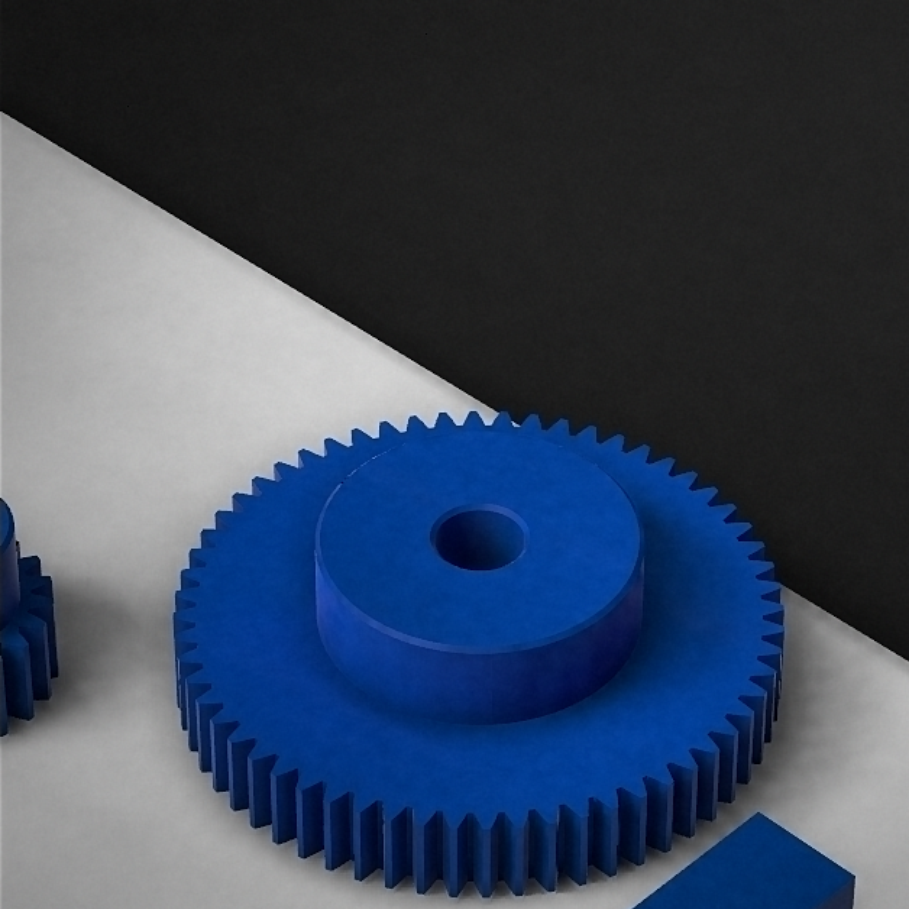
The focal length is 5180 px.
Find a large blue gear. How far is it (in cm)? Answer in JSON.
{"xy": [494, 725], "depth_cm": 52.1}
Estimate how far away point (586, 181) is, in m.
0.61
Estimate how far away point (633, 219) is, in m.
0.61
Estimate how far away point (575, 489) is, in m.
0.53
